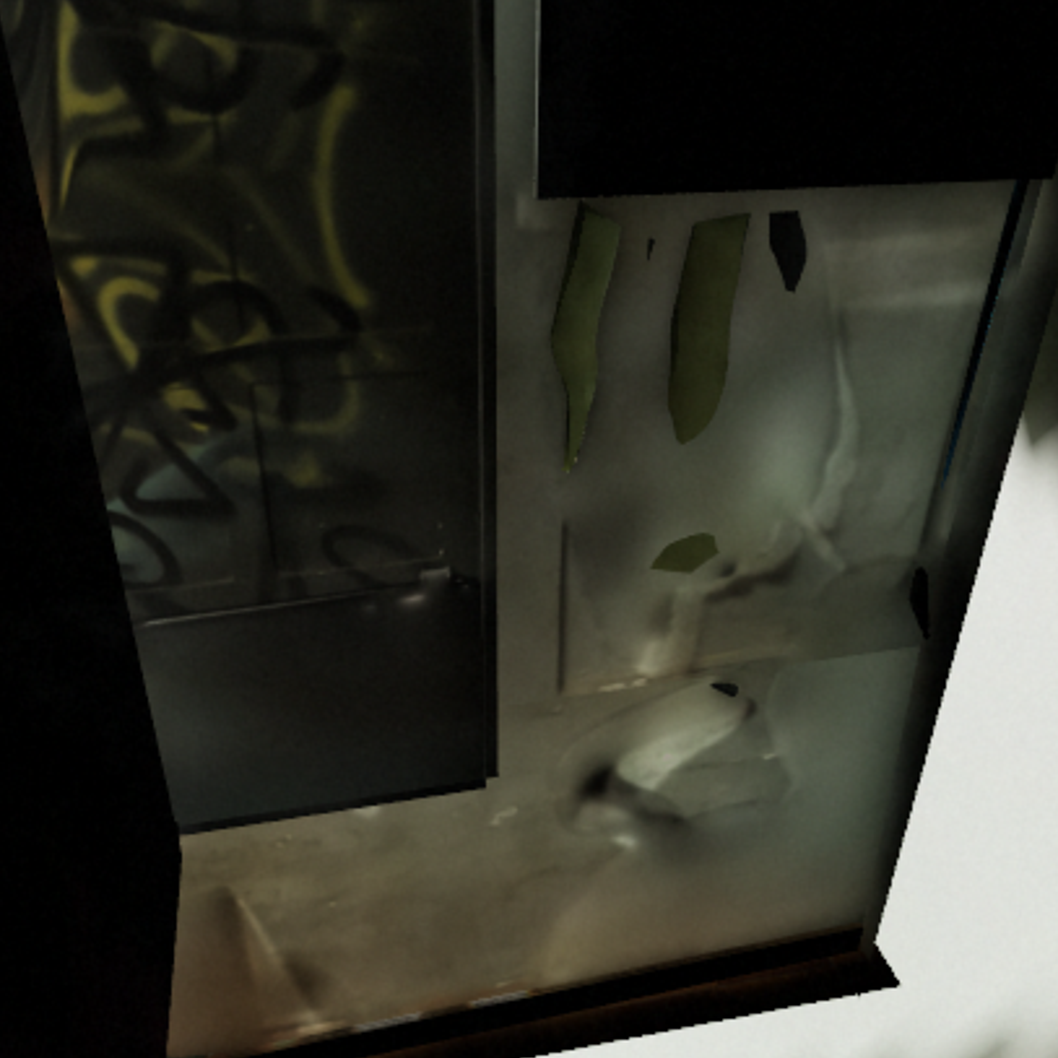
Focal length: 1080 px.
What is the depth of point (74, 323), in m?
0.960
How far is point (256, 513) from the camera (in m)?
1.099
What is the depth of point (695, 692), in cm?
157.8
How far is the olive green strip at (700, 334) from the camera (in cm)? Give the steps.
Actual size ≈ 27.2 cm
Endpoints: (684, 444), (718, 218)
Size in pixels = sqrt((718 - 684)^2 + (444 - 218)^2) = 229 px
Depth = focal length * actual size / size in pixels = 1080 * 27.2 / 229 = 128.3 cm
